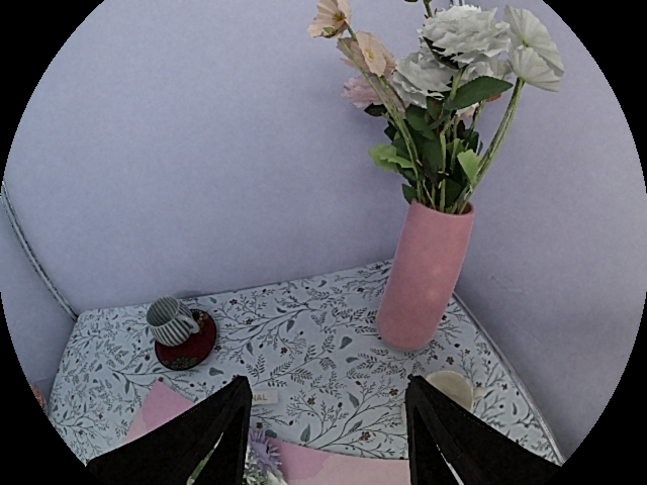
### Lateral offset, tool tip to the pink vase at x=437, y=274?
140mm right

### Lateral offset, tool tip to the white peony spray at x=449, y=52?
82mm right

### Lateral offset, tool tip to the white poppy spray at x=473, y=162?
146mm right

### Lateral offset, tool tip to the peach poppy spray at x=361, y=46?
28mm right

